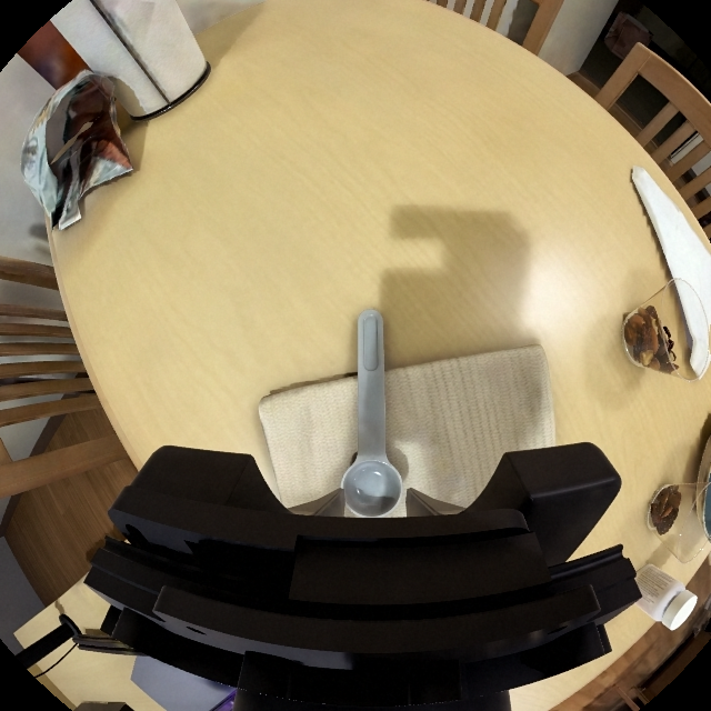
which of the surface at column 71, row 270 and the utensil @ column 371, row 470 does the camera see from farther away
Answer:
the surface at column 71, row 270
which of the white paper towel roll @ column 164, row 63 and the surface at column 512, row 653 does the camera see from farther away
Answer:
the white paper towel roll @ column 164, row 63
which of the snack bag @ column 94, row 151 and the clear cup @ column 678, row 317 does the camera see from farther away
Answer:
the snack bag
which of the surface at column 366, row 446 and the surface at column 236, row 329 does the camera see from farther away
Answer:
the surface at column 236, row 329
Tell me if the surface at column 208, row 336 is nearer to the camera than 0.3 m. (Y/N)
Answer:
Y
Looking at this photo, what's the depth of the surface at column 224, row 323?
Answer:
0.245 m
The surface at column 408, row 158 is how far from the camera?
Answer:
0.251 m
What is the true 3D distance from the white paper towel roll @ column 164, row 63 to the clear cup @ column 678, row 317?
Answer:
0.634 m
